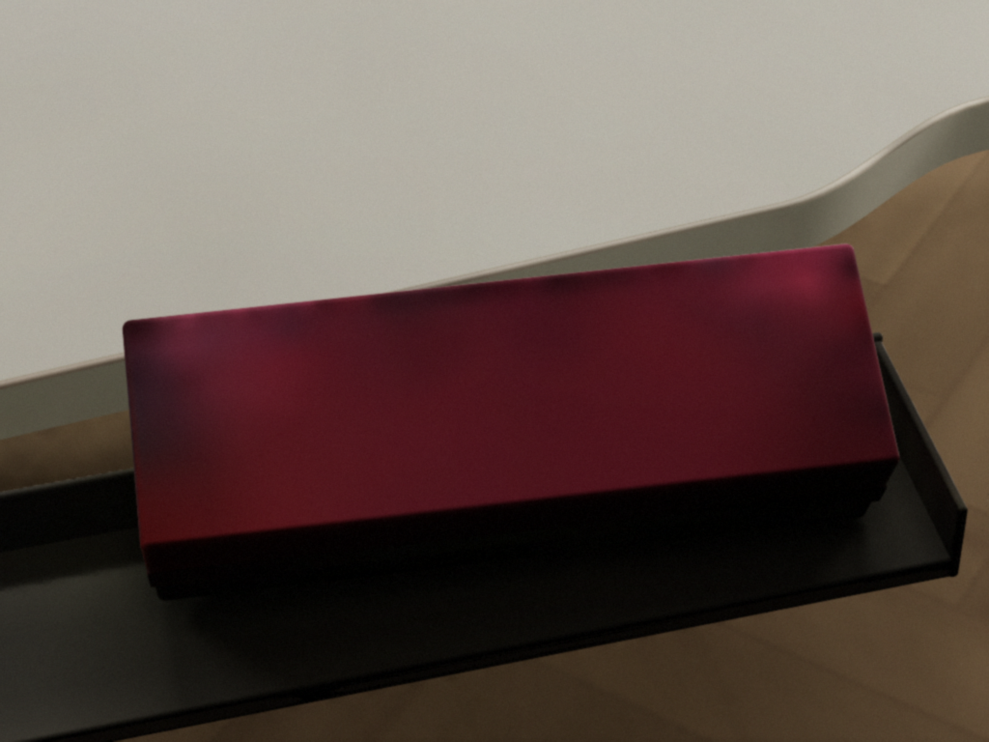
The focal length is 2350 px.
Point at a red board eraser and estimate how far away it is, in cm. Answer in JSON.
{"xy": [713, 359], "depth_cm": 41.6}
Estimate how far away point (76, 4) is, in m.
0.875
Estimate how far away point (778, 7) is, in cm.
85.8
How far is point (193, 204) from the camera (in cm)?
78.5
